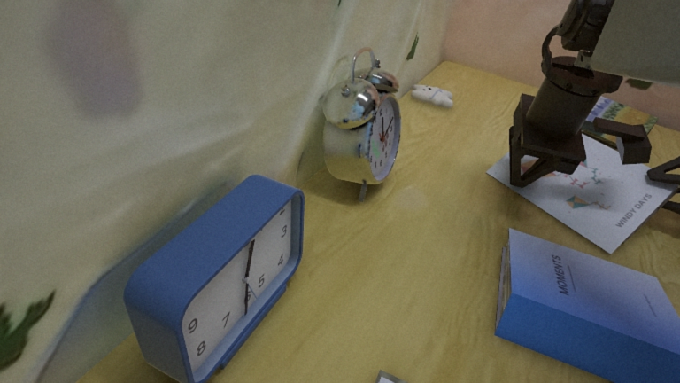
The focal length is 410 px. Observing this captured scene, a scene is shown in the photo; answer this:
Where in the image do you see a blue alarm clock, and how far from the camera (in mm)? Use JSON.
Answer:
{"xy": [192, 287], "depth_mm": 237}

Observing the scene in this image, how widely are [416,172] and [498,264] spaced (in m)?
0.167

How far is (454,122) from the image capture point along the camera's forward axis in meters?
0.678

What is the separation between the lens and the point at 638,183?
1.644 ft

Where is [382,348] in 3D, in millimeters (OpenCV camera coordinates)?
(35, 129, 338)

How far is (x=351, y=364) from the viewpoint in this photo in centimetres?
32.4

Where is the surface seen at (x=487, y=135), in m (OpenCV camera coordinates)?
(0.236, -0.090, 0.659)

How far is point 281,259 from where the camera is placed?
0.361 meters

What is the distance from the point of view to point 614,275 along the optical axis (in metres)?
0.411

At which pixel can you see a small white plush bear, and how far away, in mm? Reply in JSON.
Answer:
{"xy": [434, 93], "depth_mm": 716}

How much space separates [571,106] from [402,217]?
208 millimetres

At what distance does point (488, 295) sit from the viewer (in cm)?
39.8

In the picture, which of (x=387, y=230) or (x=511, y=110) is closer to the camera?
(x=387, y=230)

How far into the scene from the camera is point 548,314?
348 millimetres

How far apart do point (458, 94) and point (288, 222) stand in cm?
54.2

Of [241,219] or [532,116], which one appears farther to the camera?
[532,116]

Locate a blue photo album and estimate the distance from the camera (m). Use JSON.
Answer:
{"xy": [629, 341], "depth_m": 0.334}

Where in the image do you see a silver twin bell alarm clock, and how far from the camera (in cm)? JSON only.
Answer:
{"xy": [365, 139], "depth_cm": 42.4}

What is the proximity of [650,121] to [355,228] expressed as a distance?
0.593 meters

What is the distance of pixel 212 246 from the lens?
26.4 cm
